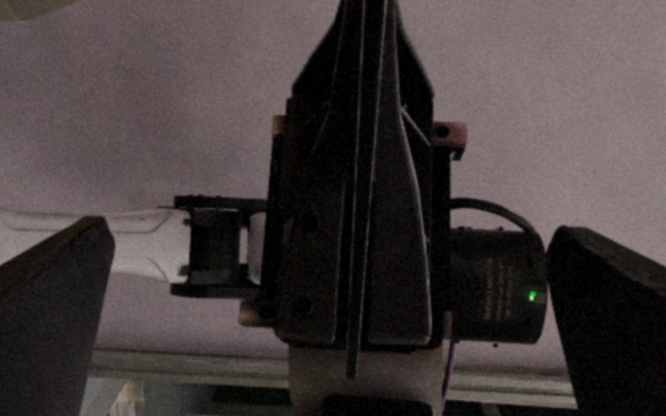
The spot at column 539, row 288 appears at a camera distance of 0.345 m.
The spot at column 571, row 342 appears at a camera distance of 0.138 m.
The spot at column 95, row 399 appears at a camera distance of 1.323 m.
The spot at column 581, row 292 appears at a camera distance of 0.132 m.
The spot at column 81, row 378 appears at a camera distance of 0.133 m.
